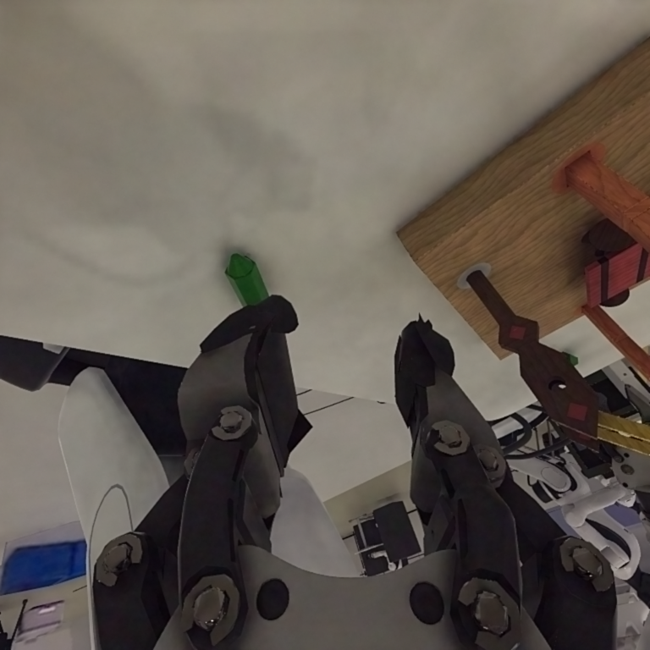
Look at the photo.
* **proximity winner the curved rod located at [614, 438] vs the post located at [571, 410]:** post
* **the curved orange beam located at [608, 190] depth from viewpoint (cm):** 16.5
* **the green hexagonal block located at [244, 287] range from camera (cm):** 19.8
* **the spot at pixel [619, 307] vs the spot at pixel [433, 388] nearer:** spot at pixel [433, 388]
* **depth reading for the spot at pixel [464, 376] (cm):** 47.2
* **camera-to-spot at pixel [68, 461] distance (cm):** 50.9
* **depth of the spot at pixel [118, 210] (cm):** 15.9
